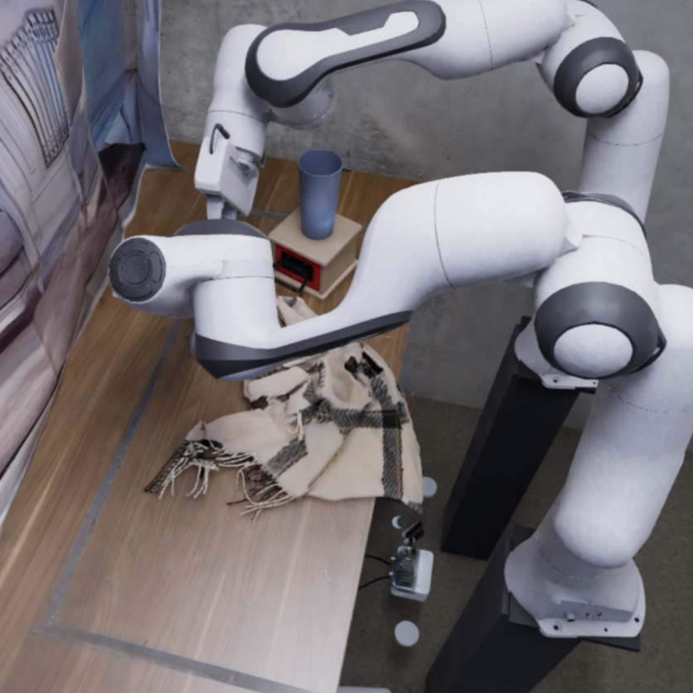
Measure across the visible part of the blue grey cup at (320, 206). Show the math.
Real size: about 18.3 cm
Opposite edges: (320, 149), (320, 239)
Size in the image = 239 - 149 = 90 px
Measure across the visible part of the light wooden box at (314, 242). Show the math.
Real size: about 18.4 cm
Opposite edges: (287, 217), (348, 273)
Size in the image = sqrt((348 - 287)^2 + (273 - 217)^2) = 83 px
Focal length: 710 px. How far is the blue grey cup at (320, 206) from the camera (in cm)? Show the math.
Depth = focal length * real size / size in the image = 710 * 18.3 / 90 = 144.4 cm
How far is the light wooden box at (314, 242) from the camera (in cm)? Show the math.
Depth = focal length * real size / size in the image = 710 * 18.4 / 83 = 157.4 cm
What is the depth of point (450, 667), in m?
1.550
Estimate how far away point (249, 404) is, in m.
1.379
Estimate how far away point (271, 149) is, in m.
1.864
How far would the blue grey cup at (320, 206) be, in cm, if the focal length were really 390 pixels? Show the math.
Depth = focal length * real size / size in the image = 390 * 18.3 / 90 = 79.3 cm
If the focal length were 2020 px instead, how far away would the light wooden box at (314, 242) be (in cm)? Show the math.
Depth = focal length * real size / size in the image = 2020 * 18.4 / 83 = 447.8 cm
